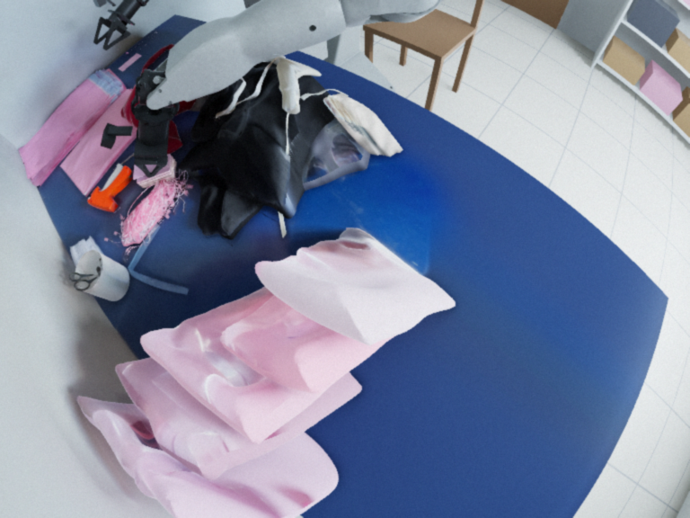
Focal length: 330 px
**closer one? the spot at pixel [260, 7] / the translucent grey plastic bag located at [336, 145]**
spot at pixel [260, 7]

**When you look at this photo, can you tell me which of the two, the spot at pixel [554, 152] or the pink plastic bag located at [78, 112], is positioned farther away from the camera that took it?**
spot at pixel [554, 152]

**distance from camera to the spot at pixel [202, 413]? In cm, please. Leave out the unit.**
29.2

**How far away does the spot at pixel [340, 108] sit from the point where this was shot? In cm, please. Leave out the unit.**
53.9

**the camera and the spot at pixel [299, 406] more than 21 cm apart? Return a boolean.**
true

